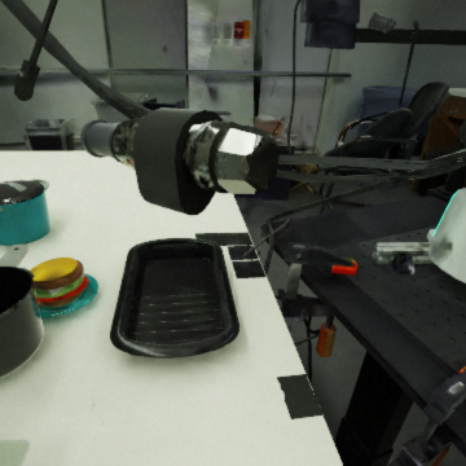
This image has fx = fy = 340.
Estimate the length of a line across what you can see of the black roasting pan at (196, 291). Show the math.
True size ≈ 15.2 cm
Edge pixels: (117, 298), (233, 298)
Size in the image = 233 − 117 = 116 px
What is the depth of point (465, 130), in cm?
42.3
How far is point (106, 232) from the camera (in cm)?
66.6
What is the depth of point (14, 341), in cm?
36.2
